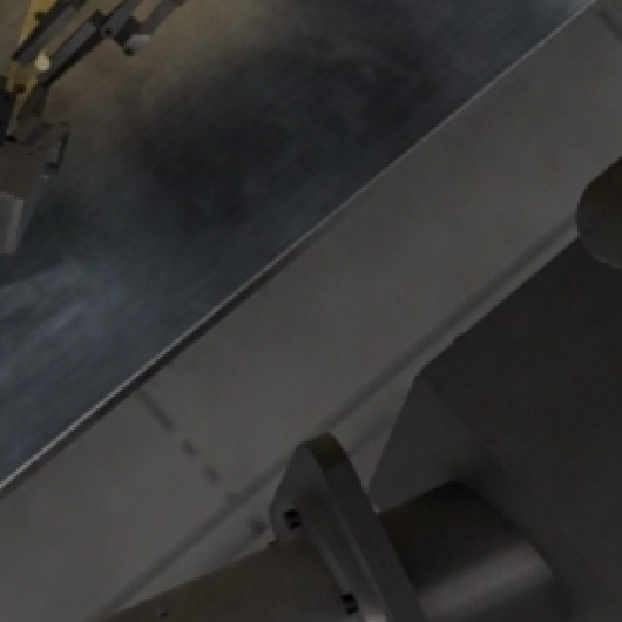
How far is point <34, 573> from point <489, 583>? In m, please. Return JSON.
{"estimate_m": 1.28}
What depth would a depth sensor at the camera report for point <583, 59>? In m, please. Return JSON.
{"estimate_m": 2.79}
camera distance: point <585, 95> less than point <334, 618>? Return JSON.
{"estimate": false}
Along the viewing direction, how far away is point <167, 219>? In m, please. Return JSON.
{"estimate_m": 1.94}
What's the camera depth reading for point <489, 583>? In m, please. Return JSON.
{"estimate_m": 1.38}
What's the depth of point <165, 517> in this frame? In m, please. Return JSON.
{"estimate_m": 2.63}
